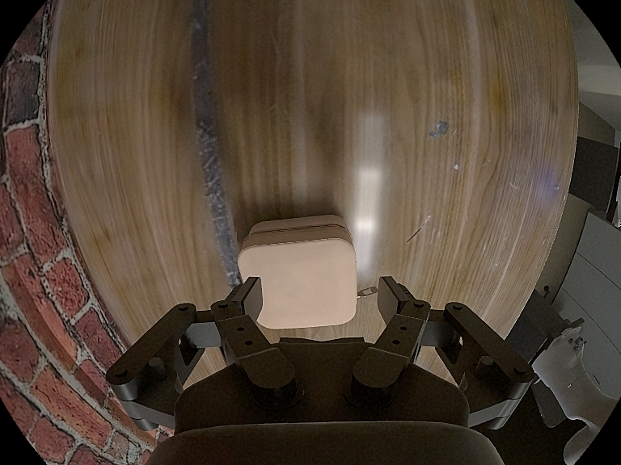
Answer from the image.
The camera depth at the pink jewelry box located at column 283, row 253 is 7.4 in.
From the lens, pixel column 217, row 342 is about 3.9 in away.
From the pink jewelry box located at column 283, row 253 to pixel column 500, row 207 it is 10.0 in.
Relative to the camera, pixel column 166, row 323 sits at a depth of 3.3 in.
